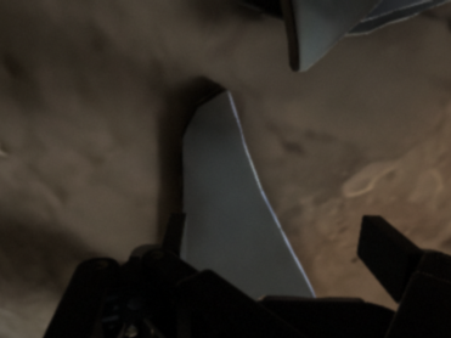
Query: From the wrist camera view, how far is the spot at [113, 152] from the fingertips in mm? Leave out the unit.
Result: 134
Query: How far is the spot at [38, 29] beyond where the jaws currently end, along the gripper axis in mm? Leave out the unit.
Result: 70
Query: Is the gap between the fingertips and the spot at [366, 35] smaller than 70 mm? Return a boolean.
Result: False
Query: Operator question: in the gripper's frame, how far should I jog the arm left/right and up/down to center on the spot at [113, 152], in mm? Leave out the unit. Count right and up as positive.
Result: [-105, 17]
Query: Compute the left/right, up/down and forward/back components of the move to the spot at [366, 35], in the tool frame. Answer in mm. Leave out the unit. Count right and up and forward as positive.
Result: [69, 98, 69]
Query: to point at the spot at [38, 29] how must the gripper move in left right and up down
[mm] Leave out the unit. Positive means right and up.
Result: [-145, 102]
